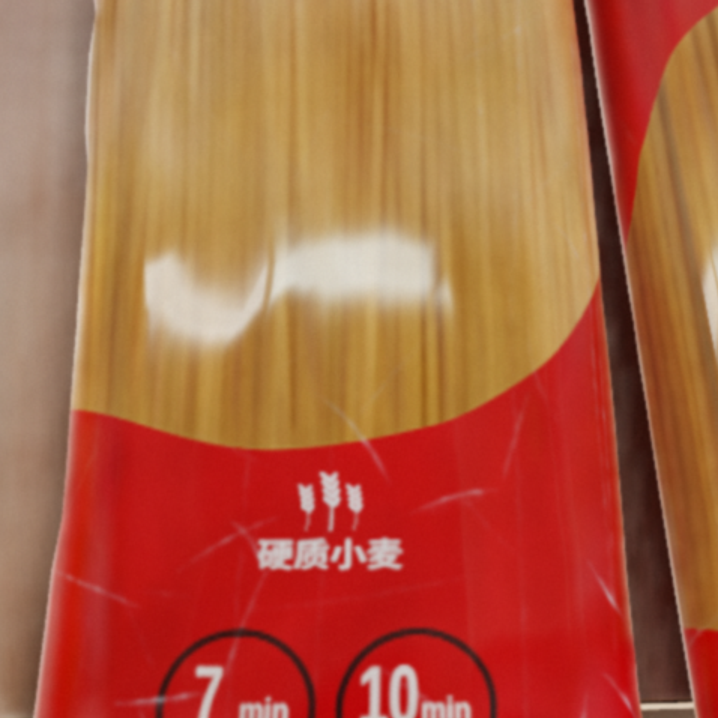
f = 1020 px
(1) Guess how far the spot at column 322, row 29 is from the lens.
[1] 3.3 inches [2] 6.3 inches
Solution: [2] 6.3 inches
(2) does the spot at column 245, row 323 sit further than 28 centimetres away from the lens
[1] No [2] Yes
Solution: [1] No
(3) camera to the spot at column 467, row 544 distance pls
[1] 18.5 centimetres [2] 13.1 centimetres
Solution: [2] 13.1 centimetres
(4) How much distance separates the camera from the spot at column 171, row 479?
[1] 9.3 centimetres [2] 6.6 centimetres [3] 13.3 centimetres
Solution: [3] 13.3 centimetres
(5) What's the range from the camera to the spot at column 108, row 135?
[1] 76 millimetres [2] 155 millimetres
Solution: [2] 155 millimetres
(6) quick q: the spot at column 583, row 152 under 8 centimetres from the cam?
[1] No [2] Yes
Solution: [1] No
